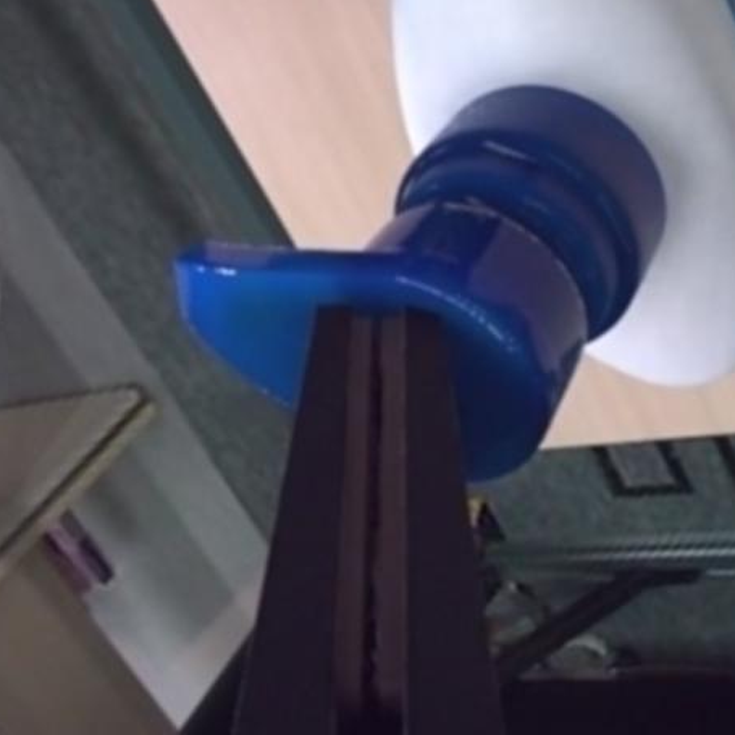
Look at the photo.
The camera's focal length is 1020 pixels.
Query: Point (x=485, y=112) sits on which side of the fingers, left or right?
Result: right
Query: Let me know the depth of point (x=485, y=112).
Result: 139 millimetres
